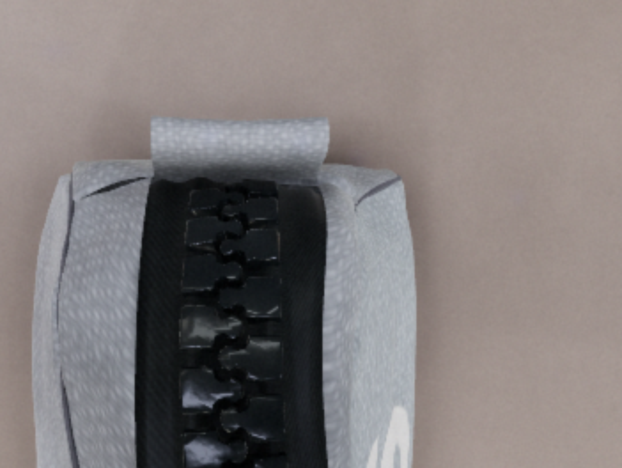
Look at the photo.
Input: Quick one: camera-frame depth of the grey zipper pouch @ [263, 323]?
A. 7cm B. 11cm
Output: B
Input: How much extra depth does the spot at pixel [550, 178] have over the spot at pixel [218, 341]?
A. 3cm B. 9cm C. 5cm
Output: B
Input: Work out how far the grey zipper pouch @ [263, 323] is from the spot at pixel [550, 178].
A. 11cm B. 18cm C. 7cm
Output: A
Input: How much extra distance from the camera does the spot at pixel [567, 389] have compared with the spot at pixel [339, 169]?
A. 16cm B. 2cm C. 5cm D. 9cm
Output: C
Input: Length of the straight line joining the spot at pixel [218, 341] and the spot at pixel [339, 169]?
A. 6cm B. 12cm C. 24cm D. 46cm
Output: A
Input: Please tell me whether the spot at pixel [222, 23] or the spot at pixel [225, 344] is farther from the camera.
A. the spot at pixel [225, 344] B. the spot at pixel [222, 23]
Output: B
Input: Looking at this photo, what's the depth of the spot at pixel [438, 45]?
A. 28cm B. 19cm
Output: B
